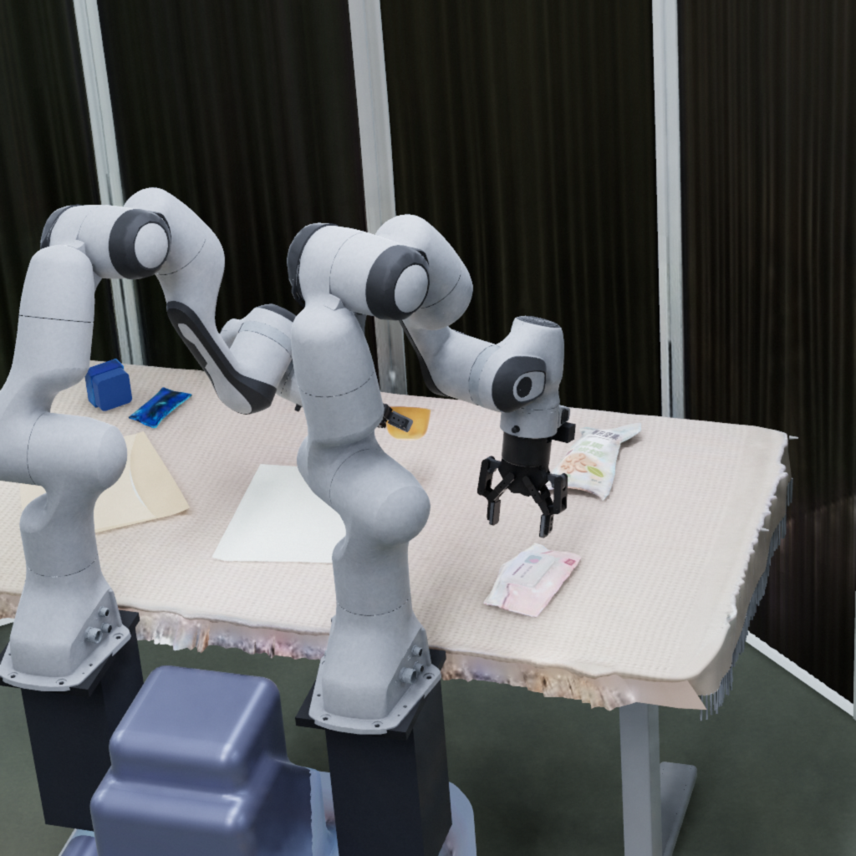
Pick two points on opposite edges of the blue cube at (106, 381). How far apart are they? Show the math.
Actual span: about 8.2 cm
Opposite edges: (100, 363), (115, 407)
Span in the image = sqrt((115 - 100)^2 + (407 - 363)^2) = 46 px
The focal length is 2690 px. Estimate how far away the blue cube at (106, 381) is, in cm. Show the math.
Distance = focal length * actual span / span in the image = 2690 * 8.2 / 46 = 479.5 cm
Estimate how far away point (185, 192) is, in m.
5.129
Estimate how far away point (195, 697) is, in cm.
396.2
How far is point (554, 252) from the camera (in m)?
5.076
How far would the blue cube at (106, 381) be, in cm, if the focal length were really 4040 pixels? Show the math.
Distance = focal length * actual span / span in the image = 4040 * 8.2 / 46 = 720.2 cm
